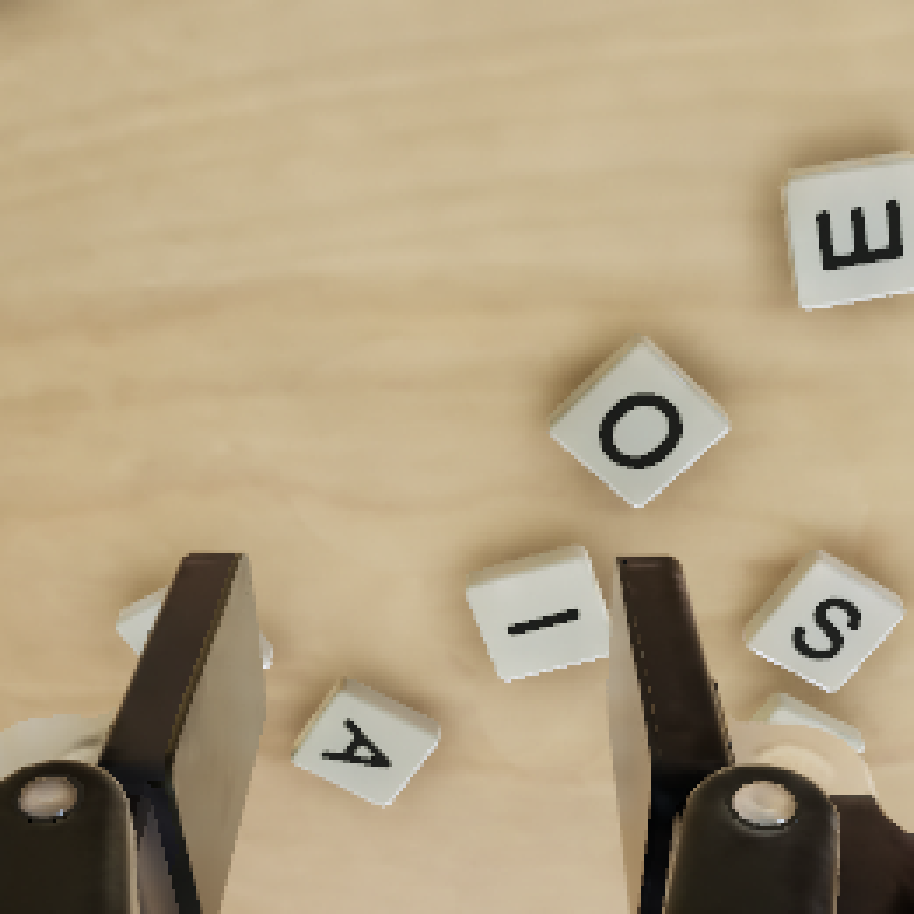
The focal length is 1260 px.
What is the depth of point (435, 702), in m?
0.20
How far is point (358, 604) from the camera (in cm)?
19.0
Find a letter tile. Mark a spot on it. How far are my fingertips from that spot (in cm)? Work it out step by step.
Where the fingertips would meet: at (433, 619), depth ≈ 13.6 cm
Letter tile: at (376, 761), depth ≈ 19.7 cm
Forward = object depth − fingertip depth = 19.7 − 13.6 = 6.1 cm
Right of the fingertips ≈ -1.3 cm
Down from the fingertips ≈ 3.4 cm
Straight-line distance = √(forward² + right² + down²) = √(6.1² + (-1.3)² + 3.4²) = 7.1 cm
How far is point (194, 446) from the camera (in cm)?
18.0
